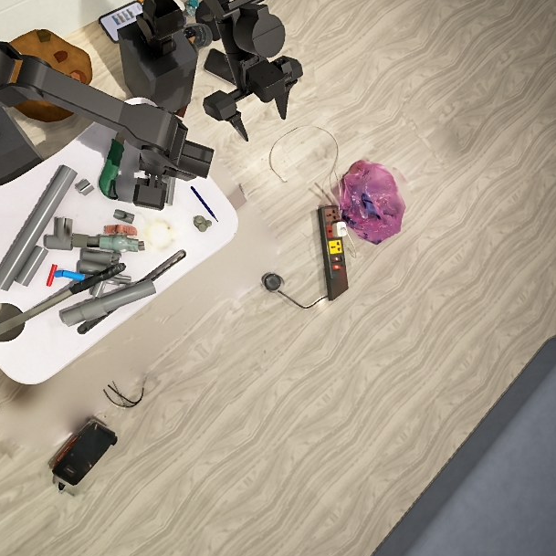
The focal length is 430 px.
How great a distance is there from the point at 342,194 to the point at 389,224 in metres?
0.184

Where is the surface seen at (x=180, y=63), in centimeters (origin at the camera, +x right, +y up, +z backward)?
(-24.4, 53.7, -106.1)

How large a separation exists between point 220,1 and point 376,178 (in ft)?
2.794

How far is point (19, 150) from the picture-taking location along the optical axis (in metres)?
0.970

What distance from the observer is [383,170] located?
55.57 inches

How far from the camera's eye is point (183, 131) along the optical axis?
75.3 centimetres

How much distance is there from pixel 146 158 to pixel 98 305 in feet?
1.202

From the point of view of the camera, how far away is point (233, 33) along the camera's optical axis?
0.653 meters

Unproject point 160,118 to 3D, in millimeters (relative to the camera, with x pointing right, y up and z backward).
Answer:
(-190, 258, -685)

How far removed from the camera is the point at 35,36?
114.3 centimetres

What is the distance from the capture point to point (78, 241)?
949 millimetres

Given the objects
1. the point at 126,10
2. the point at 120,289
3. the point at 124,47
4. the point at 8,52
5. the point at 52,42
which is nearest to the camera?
the point at 8,52

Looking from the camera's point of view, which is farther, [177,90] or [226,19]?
[177,90]

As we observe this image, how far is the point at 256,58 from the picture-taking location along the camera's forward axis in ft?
2.329

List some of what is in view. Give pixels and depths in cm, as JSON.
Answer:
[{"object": "short grey pipe", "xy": [38, 250], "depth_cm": 93.0}, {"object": "pipe valve", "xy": [83, 240], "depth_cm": 95.2}, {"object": "pink plastic bag", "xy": [377, 207], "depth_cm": 138.5}, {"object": "black rectangular box", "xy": [74, 465], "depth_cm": 117.2}, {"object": "black power strip", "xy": [330, 256], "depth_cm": 140.8}]

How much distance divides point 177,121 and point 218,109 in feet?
0.245

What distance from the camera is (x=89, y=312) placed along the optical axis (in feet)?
3.087

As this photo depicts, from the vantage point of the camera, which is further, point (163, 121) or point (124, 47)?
point (124, 47)
